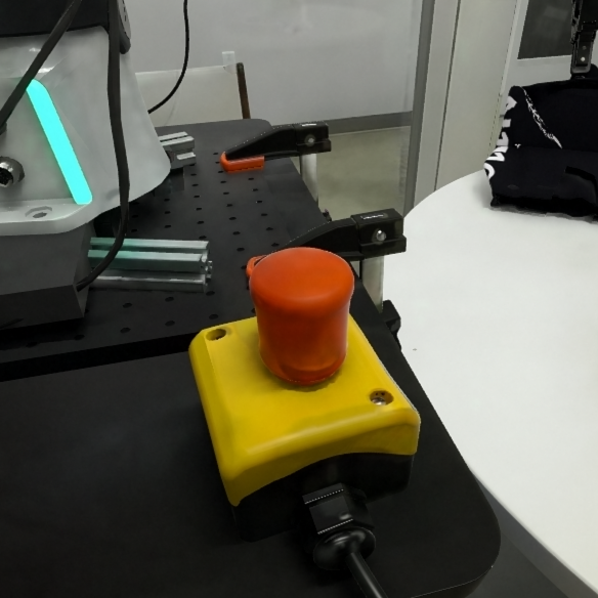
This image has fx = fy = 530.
Operator: How long would a straight line from the yellow emergency stop box seen at 317,475 to point 169,195 be?
[1] 4 inches
[2] 7 inches
[3] 13 inches
Robot: [3]
Operator: How long would a straight line from point 116,510 to the black shirt seen at 536,170 be?
[1] 45 inches
[2] 26 inches
[3] 9 inches
[4] 15 inches
Robot: [2]
Operator: How long would a straight line from point 99,110 to point 265,398 be?
[1] 9 inches
[2] 4 inches
[3] 2 inches
Robot: [1]
Operator: How long would a straight line from point 482,587 to point 162,150 be?
[1] 39 inches
[2] 19 inches
Robot: [1]
Operator: Compute the depth of the black shirt seen at 536,170 in camera coordinates.
[1] 27 inches
[2] 13 inches
[3] 57 inches
[4] 6 inches
Robot: [1]
Operator: Am I right that point 469,110 is closer to the camera than the yellow emergency stop box seen at 317,475, or not?
[1] Yes
[2] No
Robot: [2]
Operator: I want to know how far point 99,110 is from the camera.
[1] 13 inches
[2] 27 inches
Robot: [1]
Operator: How far away from the viewer does point 116,510 sit?
[1] 18 inches
[2] 9 inches
Robot: [2]
